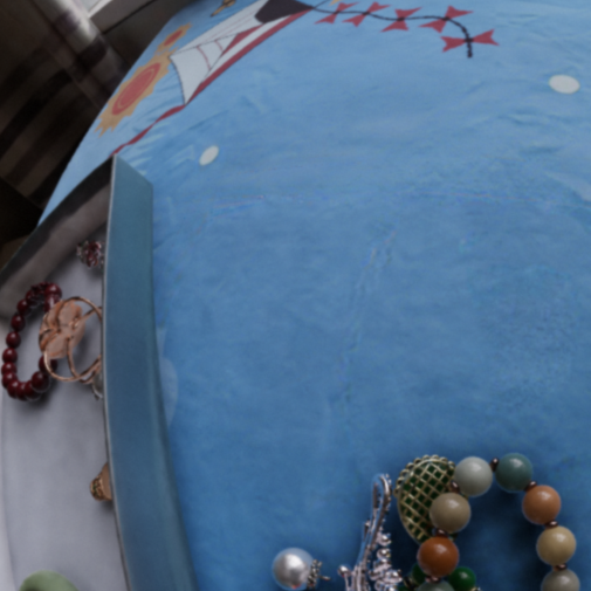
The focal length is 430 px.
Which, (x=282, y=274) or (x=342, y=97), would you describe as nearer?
(x=282, y=274)

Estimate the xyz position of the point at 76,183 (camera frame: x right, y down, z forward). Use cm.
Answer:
(-18.2, -10.1, 32.8)

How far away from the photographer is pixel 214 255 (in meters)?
0.19

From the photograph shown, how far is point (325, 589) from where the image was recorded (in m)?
0.11

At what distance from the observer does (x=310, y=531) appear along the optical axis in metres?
0.12

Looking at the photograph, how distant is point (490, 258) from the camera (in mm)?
128

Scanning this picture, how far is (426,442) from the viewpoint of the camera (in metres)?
0.11

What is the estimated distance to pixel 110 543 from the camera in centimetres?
15.7

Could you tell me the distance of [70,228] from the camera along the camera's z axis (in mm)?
257

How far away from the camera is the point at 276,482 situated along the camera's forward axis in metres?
0.13

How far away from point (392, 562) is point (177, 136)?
0.26m

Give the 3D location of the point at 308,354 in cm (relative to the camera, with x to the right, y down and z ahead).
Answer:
(0.4, 2.0, 14.5)

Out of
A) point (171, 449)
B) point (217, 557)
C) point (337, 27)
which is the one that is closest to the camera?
point (217, 557)

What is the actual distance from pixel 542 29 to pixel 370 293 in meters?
0.16

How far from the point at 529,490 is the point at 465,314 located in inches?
2.22

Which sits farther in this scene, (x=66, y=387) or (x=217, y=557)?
(x=66, y=387)

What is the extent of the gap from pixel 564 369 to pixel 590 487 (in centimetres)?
3.4
